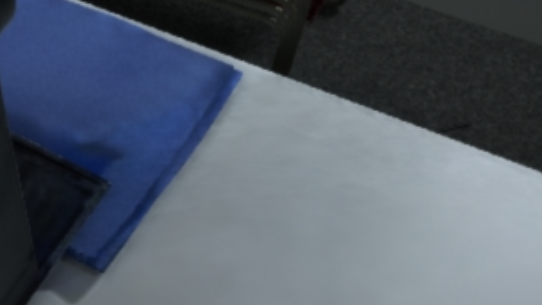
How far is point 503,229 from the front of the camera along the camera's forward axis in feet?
1.940

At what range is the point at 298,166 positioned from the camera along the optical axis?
61.0 cm

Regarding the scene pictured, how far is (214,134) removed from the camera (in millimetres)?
621

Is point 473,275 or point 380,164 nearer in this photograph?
point 473,275

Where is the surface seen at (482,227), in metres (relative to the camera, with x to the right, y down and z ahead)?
(0.125, 0.044, 0.591)

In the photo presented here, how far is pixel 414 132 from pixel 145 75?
180 millimetres

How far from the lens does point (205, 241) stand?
572 millimetres

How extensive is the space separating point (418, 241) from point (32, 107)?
257 millimetres

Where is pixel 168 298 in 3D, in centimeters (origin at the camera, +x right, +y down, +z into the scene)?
(-5.8, 8.3, 54.7)

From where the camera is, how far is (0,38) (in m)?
0.654

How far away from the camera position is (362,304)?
0.554 m

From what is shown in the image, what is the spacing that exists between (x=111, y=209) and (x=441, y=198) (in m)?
0.200

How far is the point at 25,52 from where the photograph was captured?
0.647 m

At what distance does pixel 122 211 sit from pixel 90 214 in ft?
0.063

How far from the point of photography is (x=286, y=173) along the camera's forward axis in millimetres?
606

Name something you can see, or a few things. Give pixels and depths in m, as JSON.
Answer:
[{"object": "blue cloth", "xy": [132, 140], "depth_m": 0.607}]

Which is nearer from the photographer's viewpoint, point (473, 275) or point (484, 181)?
point (473, 275)
